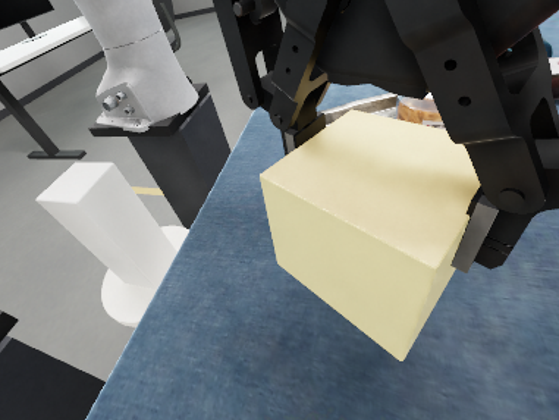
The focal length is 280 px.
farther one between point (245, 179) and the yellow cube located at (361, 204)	point (245, 179)
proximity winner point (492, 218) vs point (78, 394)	point (492, 218)
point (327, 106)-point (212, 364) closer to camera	point (212, 364)
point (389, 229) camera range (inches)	3.6
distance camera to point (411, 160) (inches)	4.5
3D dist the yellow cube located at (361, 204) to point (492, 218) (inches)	1.4
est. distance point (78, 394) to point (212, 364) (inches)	10.2
